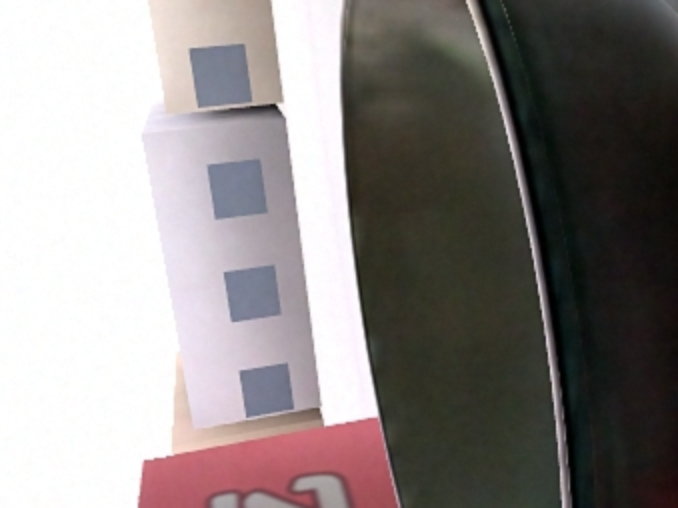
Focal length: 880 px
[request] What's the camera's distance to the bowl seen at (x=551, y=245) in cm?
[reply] 10.8cm
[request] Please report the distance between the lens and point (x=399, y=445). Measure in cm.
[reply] 27.7cm
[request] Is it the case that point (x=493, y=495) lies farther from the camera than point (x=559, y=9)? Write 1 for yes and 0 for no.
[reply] 1
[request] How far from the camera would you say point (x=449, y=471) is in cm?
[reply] 26.9cm
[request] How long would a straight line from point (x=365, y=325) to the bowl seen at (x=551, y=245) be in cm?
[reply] 18.6cm
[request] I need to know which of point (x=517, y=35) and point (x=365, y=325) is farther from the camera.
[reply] Point (x=365, y=325)
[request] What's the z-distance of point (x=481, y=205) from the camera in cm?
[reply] 27.8cm
